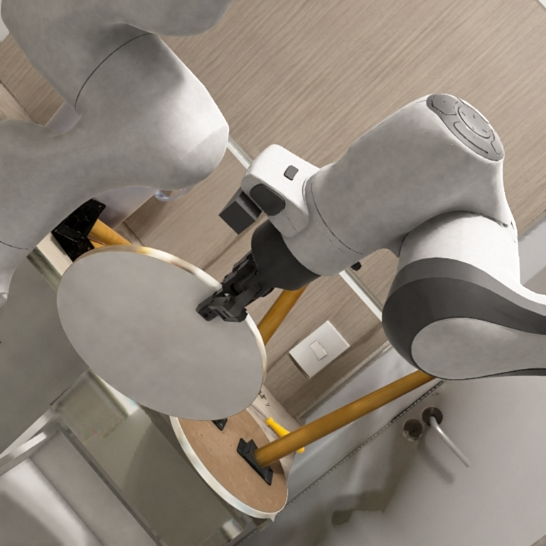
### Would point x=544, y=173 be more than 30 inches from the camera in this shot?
yes

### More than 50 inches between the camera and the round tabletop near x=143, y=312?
no

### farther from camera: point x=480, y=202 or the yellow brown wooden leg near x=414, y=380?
yellow brown wooden leg near x=414, y=380

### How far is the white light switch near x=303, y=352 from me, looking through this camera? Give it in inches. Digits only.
50.9

